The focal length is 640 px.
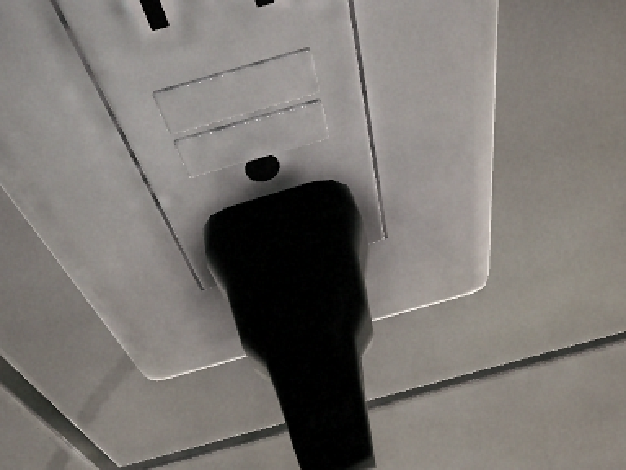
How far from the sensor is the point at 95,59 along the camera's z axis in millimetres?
76

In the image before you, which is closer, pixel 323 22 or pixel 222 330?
pixel 323 22

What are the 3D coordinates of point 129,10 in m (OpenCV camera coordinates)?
(-0.021, -0.026, 0.073)

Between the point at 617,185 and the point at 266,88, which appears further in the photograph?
the point at 617,185

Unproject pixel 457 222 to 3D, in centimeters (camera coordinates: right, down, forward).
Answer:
(2.5, -0.2, 11.3)

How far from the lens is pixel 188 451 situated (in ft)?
0.57

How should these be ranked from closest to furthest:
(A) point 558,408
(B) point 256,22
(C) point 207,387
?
(B) point 256,22 < (C) point 207,387 < (A) point 558,408

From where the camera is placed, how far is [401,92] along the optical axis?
0.09 m

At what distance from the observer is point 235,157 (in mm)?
90

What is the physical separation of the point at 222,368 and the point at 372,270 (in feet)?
0.16

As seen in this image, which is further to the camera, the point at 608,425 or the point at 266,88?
the point at 608,425

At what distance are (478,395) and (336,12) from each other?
13.3 cm

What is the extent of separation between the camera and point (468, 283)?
0.13 m

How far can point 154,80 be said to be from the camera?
0.08m

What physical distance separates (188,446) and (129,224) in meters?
0.09

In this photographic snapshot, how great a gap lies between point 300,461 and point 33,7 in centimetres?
6.3

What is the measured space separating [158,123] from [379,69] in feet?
0.10

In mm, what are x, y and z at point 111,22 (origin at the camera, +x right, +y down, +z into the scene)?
(-23, -25, 74)

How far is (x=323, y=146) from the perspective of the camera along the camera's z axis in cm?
9.3

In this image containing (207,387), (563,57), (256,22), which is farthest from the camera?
(207,387)

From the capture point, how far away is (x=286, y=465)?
190 mm

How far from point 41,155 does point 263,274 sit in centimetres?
3.4

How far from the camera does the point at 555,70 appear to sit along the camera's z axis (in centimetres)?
10.4
